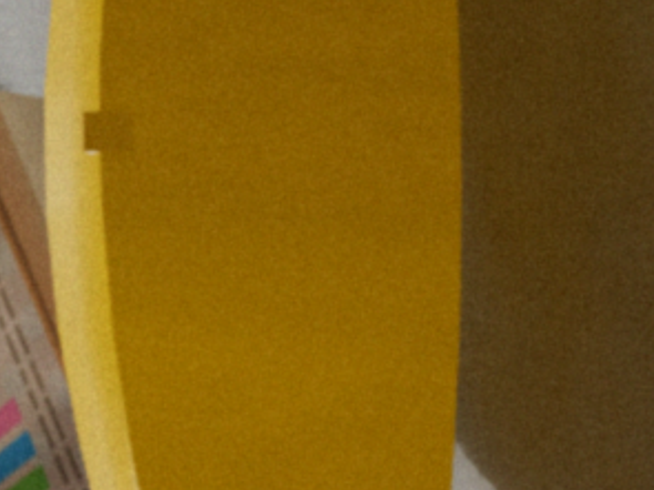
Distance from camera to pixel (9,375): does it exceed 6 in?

yep

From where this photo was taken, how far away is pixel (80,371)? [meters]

around 0.048 m

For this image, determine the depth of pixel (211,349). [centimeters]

around 4.3 cm

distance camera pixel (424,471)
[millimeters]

around 46 mm

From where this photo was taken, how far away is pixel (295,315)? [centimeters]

around 4.2 cm

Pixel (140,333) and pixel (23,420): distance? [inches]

around 11.7 in

